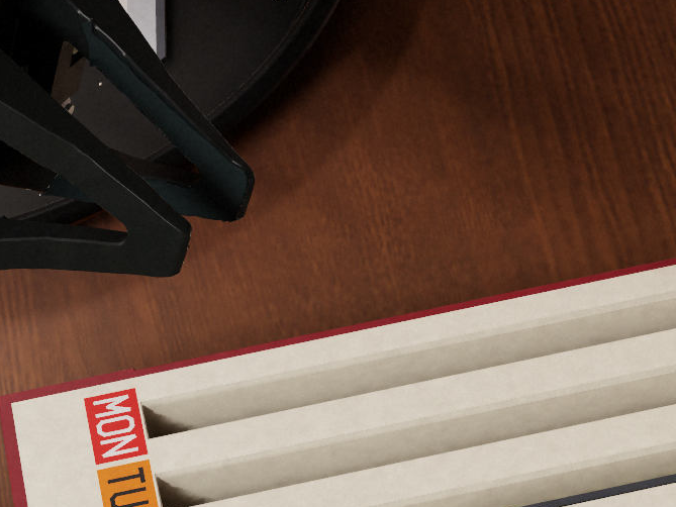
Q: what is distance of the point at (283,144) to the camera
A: 45 inches
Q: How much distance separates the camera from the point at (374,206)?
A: 44 inches
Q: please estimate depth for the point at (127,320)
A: 43 inches
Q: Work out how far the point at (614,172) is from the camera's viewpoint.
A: 44 inches
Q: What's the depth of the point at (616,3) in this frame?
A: 46 inches
